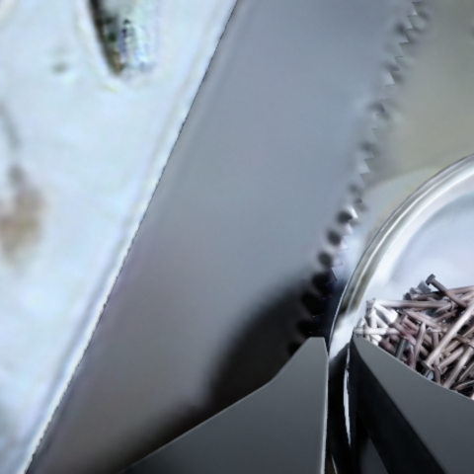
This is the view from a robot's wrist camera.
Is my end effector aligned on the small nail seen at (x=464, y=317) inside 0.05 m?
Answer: yes
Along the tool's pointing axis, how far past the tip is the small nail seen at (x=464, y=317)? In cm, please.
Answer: 2.3
